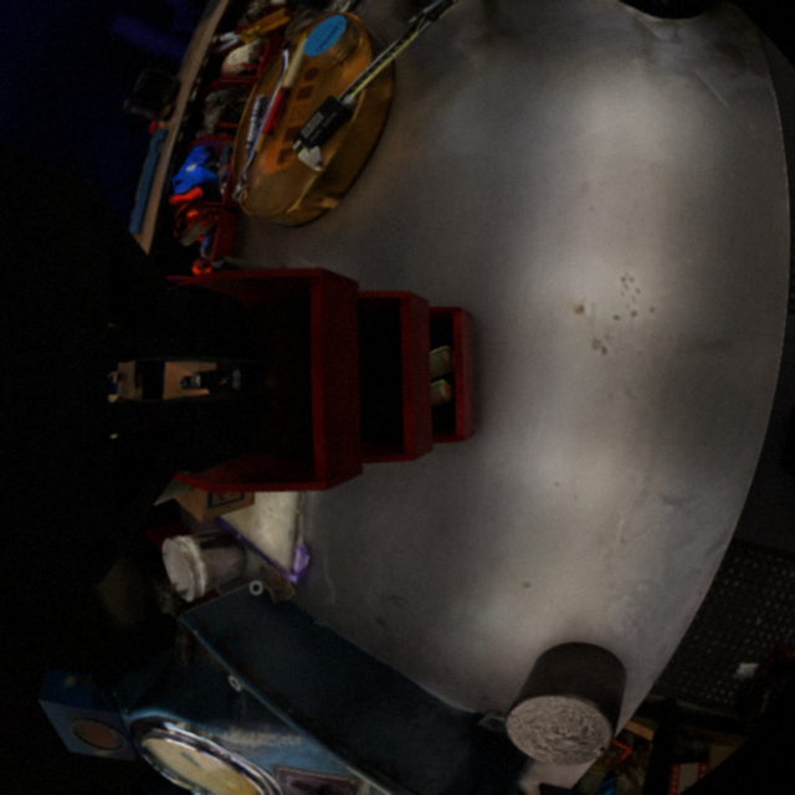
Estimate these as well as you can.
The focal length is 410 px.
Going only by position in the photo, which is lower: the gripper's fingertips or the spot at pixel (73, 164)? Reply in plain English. In the photo, the gripper's fingertips appear lower than the spot at pixel (73, 164).
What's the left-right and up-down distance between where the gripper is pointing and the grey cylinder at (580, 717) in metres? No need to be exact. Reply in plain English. The sideways and vertical offset from the gripper's axis to the grey cylinder at (580, 717) is 0.21 meters to the right and 0.25 meters down.
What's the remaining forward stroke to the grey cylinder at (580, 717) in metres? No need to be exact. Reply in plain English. Counting only the direction the gripper points, the grey cylinder at (580, 717) is ahead of the jaw tips by 0.03 meters.
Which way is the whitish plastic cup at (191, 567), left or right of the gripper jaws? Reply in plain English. The lateral correction needed for the whitish plastic cup at (191, 567) is to the left.
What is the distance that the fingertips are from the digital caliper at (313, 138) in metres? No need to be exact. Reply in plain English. Measured from the fingertips, the digital caliper at (313, 138) is 0.29 meters away.
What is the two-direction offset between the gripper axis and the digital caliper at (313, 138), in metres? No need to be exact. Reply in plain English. To center the digital caliper at (313, 138) on the tool axis, the gripper moves 0.02 meters to the left and 0.24 meters up.
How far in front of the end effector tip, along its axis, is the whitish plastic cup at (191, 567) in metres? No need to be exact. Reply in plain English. In the gripper's forward direction, the gap from the tips to the whitish plastic cup at (191, 567) measures 0.23 meters.
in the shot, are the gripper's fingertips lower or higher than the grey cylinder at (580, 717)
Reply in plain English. In the shot, the gripper's fingertips appear higher than the grey cylinder at (580, 717).
